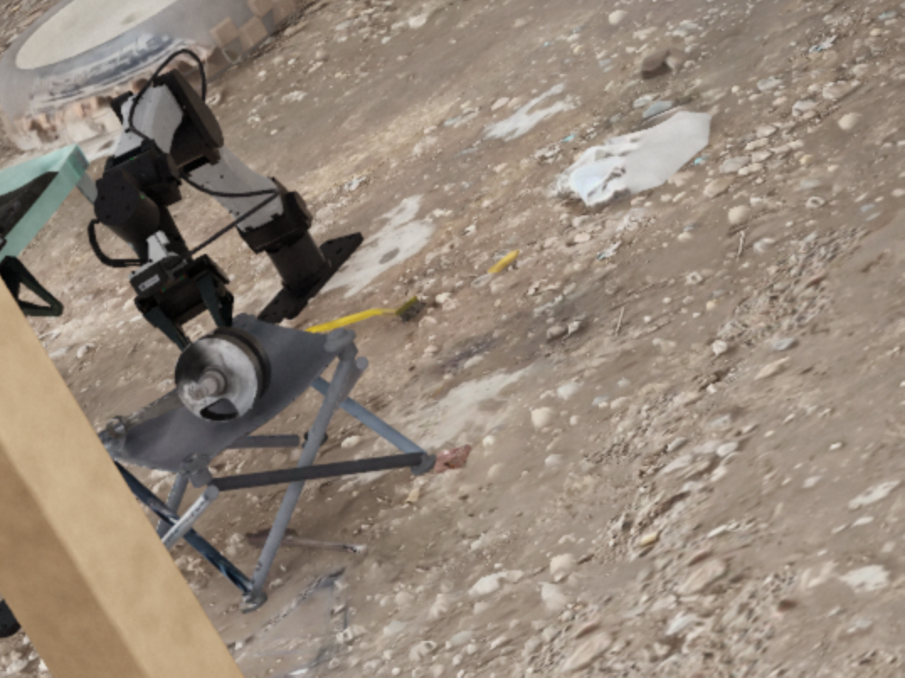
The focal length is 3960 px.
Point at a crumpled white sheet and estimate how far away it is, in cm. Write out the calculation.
Location: (675, 140)
Edge pixels: (555, 194), (709, 132)
Size in the image = √((709 - 555)² + (194 - 132)²) = 166 px
Real size ≈ 21.8 cm
Depth = focal length · real size / size in the image = 3960 · 21.8 / 166 = 520.0 cm
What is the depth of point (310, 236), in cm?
515.7
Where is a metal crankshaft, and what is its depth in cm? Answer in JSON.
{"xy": [214, 372], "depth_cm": 437.5}
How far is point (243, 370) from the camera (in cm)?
437.8
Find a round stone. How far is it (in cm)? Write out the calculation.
Location: (666, 61)
Edge pixels: (639, 73), (682, 51)
Size in the image = √((682 - 639)² + (73 - 51)²) = 48 px
Real size ≈ 6.6 cm
Depth = focal length · real size / size in the image = 3960 · 6.6 / 48 = 544.5 cm
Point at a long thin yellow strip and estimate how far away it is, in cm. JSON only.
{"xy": [411, 307], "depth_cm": 484.0}
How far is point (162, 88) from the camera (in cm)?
483.0
